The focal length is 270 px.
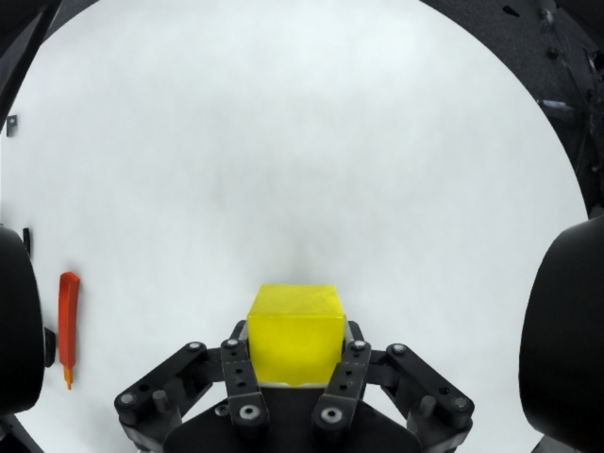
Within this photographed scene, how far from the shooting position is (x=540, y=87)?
0.800 meters

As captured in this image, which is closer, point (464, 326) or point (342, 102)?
point (342, 102)

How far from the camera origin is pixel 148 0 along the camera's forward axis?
0.173 metres

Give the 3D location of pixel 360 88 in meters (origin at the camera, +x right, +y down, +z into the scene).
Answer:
(0.045, -0.106, 0.186)

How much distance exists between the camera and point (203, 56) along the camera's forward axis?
0.183m

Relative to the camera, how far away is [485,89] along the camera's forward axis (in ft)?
0.596

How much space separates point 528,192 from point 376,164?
0.160m

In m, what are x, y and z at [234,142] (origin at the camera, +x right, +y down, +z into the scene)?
(-0.051, -0.063, 0.193)

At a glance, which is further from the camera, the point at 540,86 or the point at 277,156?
the point at 540,86

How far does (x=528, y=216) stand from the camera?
0.196 m

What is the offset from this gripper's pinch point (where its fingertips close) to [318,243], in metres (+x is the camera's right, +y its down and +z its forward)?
(0.015, -0.052, 0.031)

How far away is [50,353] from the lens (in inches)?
7.95

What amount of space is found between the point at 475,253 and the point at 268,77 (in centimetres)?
22.3

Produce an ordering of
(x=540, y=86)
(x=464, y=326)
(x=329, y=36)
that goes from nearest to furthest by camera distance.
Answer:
(x=329, y=36) < (x=464, y=326) < (x=540, y=86)

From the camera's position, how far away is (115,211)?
0.660 ft

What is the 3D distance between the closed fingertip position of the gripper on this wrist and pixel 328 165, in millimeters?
114

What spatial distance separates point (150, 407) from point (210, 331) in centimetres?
14.2

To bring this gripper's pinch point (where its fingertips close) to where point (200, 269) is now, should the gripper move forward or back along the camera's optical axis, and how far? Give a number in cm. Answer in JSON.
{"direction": "forward", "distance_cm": 3.5}

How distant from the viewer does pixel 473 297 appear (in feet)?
0.677

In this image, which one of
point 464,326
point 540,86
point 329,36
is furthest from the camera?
point 540,86

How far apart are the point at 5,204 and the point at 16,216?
0.040 m

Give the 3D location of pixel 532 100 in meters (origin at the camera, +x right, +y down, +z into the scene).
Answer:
(0.230, -0.126, 0.180)

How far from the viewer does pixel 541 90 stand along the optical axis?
80.2cm

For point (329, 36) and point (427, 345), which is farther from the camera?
point (427, 345)

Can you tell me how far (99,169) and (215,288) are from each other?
6.08 inches

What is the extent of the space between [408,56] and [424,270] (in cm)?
17.7

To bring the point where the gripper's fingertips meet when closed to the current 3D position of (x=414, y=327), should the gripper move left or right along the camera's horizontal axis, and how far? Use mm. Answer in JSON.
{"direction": "right", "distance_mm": 101}
